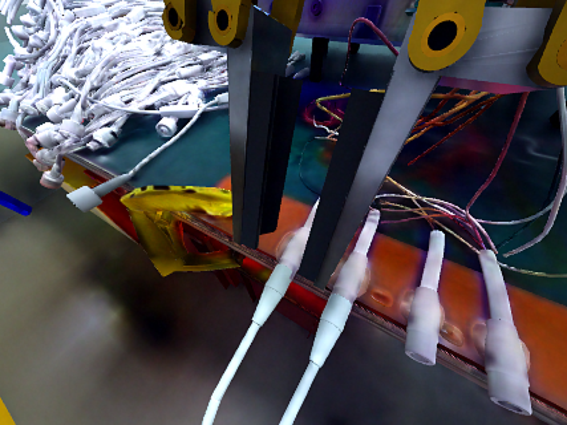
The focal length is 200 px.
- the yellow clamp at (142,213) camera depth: 16.4cm
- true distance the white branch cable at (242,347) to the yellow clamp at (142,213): 13.2cm
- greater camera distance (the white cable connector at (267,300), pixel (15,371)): pixel (15,371)
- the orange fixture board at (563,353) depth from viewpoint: 10.4cm
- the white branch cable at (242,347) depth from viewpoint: 10.2cm
